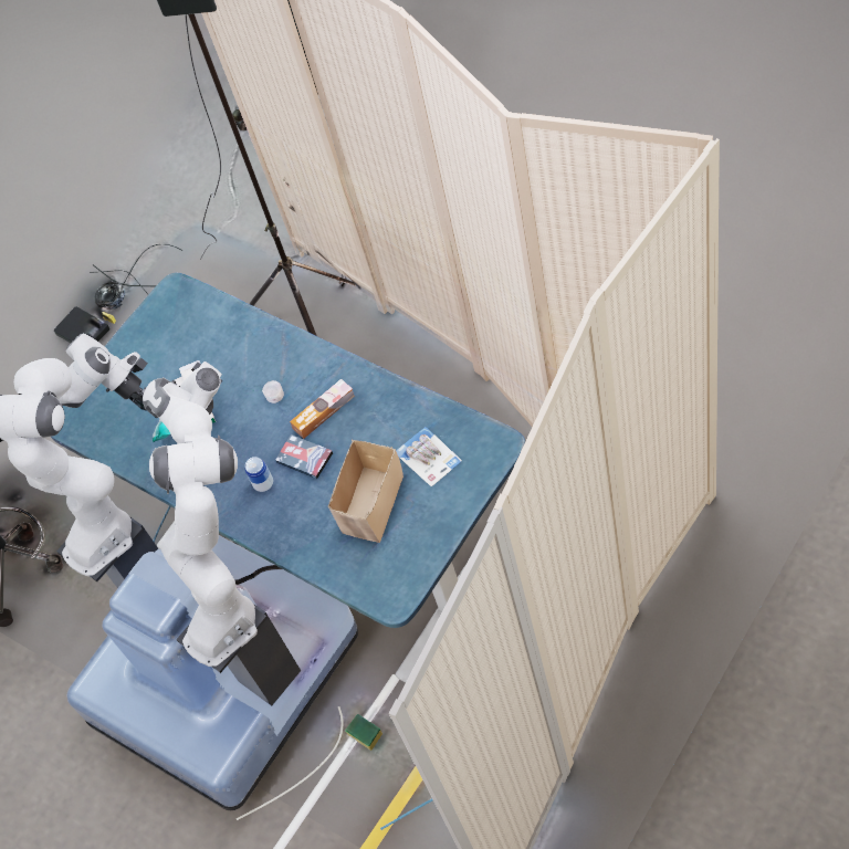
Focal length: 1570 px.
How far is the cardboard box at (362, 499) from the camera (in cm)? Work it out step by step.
Physical size: about 27.0 cm
Opposite edges: (350, 534), (381, 445)
Size in pixels = sqrt((381 - 350)^2 + (534 - 445)^2) = 94 px
Distance from the camera = focal length * physical size / size in pixels = 1570 * 27.0 / 94 = 451.0 cm
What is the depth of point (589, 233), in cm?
422.5
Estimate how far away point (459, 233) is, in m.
4.856
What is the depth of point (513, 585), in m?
3.621
